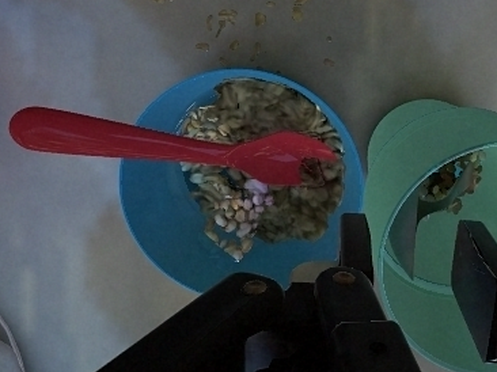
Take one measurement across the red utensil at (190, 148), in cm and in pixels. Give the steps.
True size ≈ 14.1 cm
Edge pixels: (9, 130), (301, 160)
Size in pixels = sqrt((301 - 9)^2 + (160 - 130)^2) = 294 px
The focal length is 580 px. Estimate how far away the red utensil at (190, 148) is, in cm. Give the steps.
Distance = focal length * true size / size in pixels = 580 * 14.1 / 294 = 27.8 cm
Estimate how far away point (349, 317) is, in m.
0.11
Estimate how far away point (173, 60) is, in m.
0.32
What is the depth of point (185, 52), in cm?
31.5
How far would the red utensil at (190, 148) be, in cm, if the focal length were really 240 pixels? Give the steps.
Distance = focal length * true size / size in pixels = 240 * 14.1 / 294 = 11.5 cm
